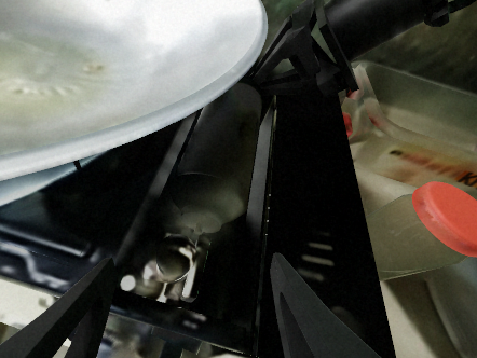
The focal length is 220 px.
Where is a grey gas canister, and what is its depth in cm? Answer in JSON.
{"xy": [210, 193], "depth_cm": 16.1}
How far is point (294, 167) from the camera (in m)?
0.189
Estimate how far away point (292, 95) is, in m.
0.258
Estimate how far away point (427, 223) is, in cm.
16.0
